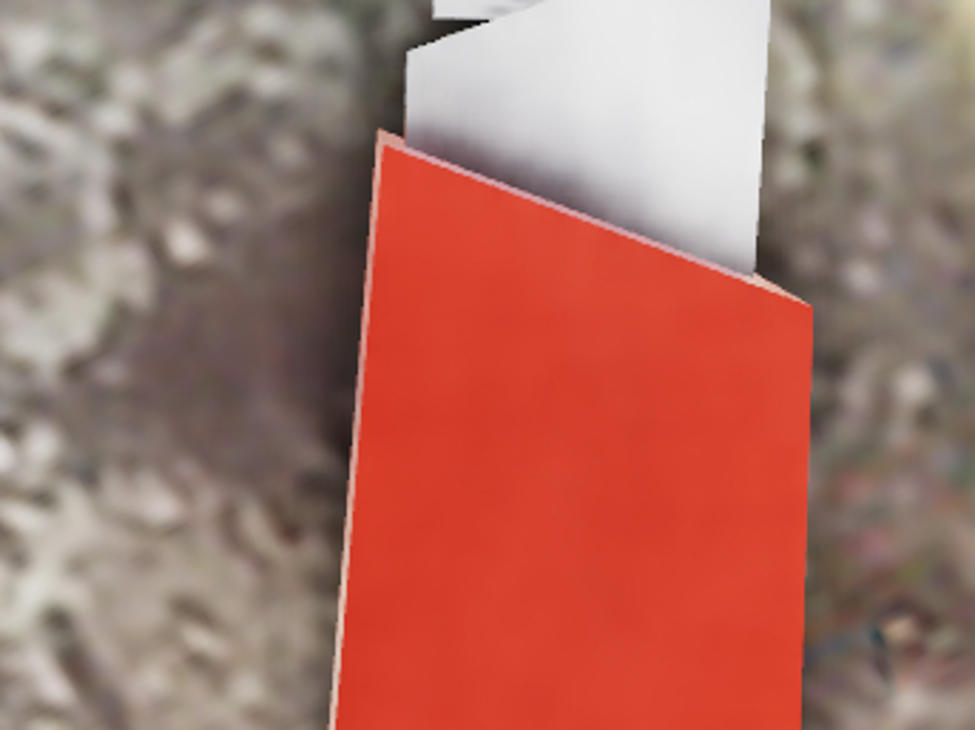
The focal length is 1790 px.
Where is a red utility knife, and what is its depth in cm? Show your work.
Pixel: (558, 362)
Endpoints: (361, 346), (809, 360)
Size in the image = sqrt((809 - 361)^2 + (360 - 346)^2) = 448 px
Real size: about 2.5 cm
Depth = focal length * real size / size in the image = 1790 * 2.5 / 448 = 10.0 cm
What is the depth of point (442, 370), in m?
0.101
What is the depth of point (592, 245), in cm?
9.9
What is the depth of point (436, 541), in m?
0.102
